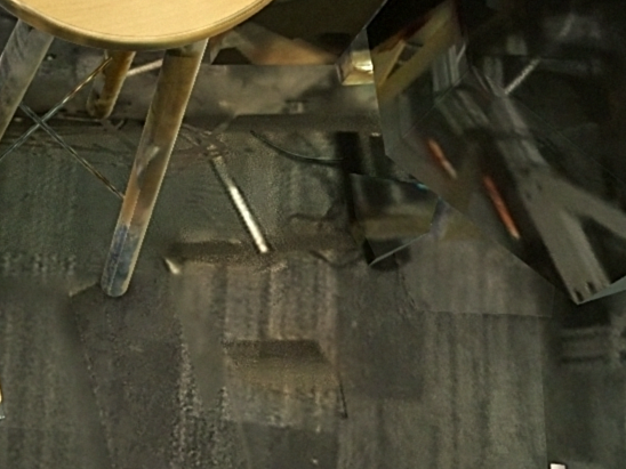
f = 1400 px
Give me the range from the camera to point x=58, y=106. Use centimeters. around 186 cm
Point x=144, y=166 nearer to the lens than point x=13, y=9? no
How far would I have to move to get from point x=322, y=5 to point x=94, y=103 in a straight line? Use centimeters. around 37 cm
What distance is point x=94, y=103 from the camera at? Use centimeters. around 209 cm
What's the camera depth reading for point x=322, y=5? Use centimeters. around 205 cm
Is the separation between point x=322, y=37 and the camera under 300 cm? yes
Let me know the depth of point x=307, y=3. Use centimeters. around 204 cm
